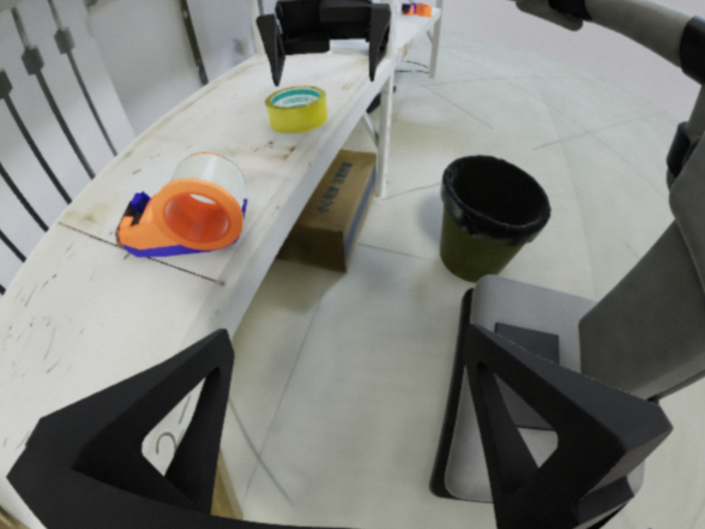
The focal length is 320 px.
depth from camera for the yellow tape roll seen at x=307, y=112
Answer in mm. 416 mm
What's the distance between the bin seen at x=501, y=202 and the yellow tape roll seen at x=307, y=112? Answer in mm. 652 mm
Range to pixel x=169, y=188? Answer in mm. 230 mm
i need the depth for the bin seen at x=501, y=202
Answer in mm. 835 mm
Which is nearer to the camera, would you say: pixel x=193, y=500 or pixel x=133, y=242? pixel x=193, y=500
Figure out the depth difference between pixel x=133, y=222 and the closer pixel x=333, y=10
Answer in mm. 42 mm
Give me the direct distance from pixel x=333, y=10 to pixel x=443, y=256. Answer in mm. 741 mm
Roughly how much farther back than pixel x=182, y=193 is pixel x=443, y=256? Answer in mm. 653 mm
